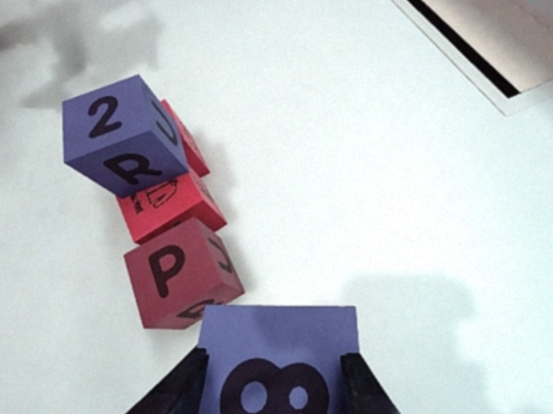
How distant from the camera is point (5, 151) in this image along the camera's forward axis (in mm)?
330

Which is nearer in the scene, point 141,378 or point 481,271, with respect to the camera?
point 481,271

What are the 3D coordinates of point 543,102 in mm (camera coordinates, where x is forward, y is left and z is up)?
(235, -241, 94)

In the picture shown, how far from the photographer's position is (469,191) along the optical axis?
21.9 cm

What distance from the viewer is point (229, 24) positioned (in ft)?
1.156

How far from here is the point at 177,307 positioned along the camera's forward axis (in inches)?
7.09

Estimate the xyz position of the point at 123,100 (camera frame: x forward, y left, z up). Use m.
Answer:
(0.185, 0.090, 0.065)

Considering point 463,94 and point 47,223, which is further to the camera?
point 47,223

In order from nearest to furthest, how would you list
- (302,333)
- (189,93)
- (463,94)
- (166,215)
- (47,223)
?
(302,333), (166,215), (463,94), (47,223), (189,93)

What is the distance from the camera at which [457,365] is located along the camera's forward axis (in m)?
0.180

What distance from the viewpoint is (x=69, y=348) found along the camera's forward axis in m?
0.236

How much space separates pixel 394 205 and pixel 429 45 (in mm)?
190

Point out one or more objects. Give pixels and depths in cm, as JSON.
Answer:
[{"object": "flat rectangular panel", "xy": [523, 53], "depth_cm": 25.7}, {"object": "purple block", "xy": [109, 129], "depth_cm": 17.7}, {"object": "red block", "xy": [171, 268], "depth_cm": 19.0}]

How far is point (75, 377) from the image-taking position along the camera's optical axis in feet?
0.746

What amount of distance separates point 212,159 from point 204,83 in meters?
0.099

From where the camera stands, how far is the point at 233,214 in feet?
0.827

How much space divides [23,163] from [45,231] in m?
0.089

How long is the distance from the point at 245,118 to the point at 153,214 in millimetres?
135
